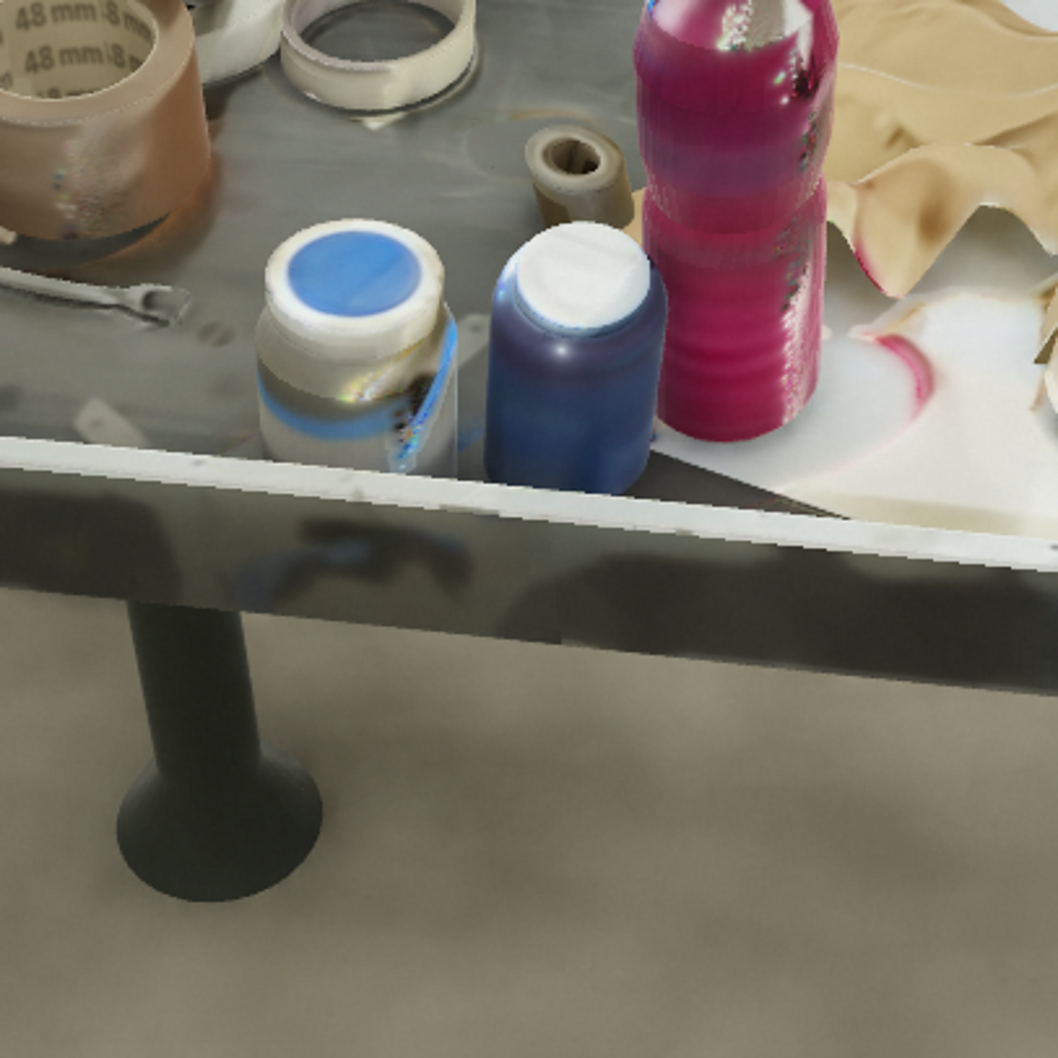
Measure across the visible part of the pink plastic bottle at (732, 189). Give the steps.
Actual size ≈ 7.3 cm
Edges: (644, 194), (826, 184)
Size in the image = √((826 - 644)² + (194 - 184)²) = 182 px
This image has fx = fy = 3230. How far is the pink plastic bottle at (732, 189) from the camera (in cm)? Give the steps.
Depth = focal length × actual size / size in the image = 3230 × 7.3 / 182 = 129.6 cm
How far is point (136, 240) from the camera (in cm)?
146.1
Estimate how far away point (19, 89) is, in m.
1.488
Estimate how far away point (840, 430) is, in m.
1.370
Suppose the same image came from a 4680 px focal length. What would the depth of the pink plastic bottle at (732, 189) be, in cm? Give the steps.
Depth = focal length × actual size / size in the image = 4680 × 7.3 / 182 = 187.7 cm
